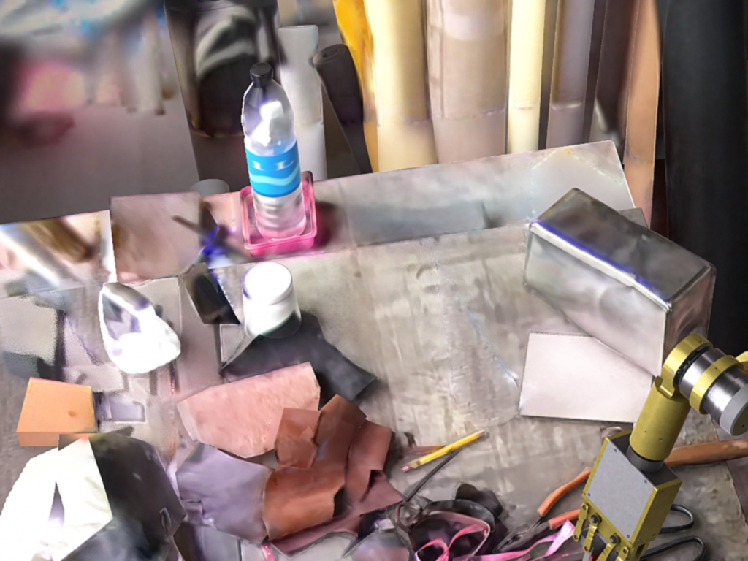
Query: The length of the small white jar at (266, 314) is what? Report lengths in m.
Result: 0.11 m.
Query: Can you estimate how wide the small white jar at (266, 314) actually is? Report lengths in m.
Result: 0.07 m.
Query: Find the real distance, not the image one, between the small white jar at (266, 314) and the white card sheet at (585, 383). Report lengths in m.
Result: 0.45 m.
